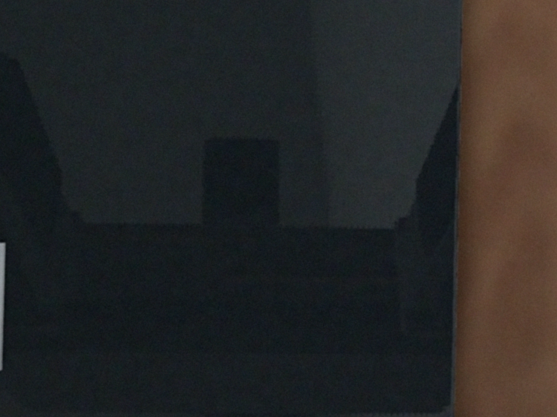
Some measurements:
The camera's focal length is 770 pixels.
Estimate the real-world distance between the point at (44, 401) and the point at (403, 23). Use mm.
Close to 84 millimetres.
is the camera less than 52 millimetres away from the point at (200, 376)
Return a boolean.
False
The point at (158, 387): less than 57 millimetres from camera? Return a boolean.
False
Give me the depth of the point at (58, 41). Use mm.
Around 121 millimetres.
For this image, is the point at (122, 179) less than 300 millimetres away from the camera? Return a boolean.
True
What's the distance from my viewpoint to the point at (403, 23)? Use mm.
Depth: 124 millimetres.
